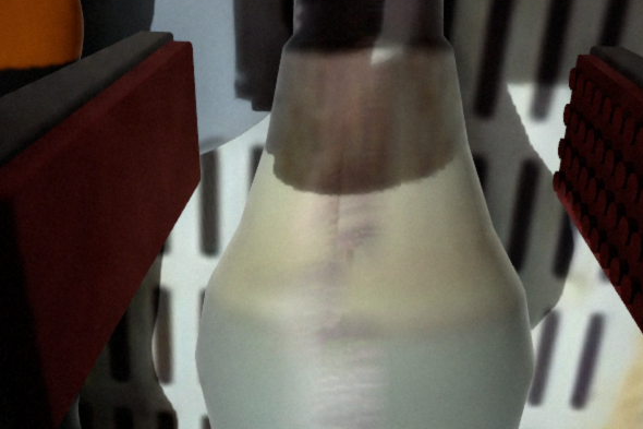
<question>What planar nudge makes the fingers point straight at pixel x=443, y=66?</question>
<answer>Right by 10 mm / up by 6 mm.</answer>
<question>Should you shift left or right to be lined up with pixel x=492, y=11?</question>
<answer>Right.</answer>
<question>How far left or right, up or down, and forward or back must the fingertips move to reach pixel x=499, y=30?</question>
<answer>Right by 23 mm / up by 7 mm / forward by 33 mm.</answer>
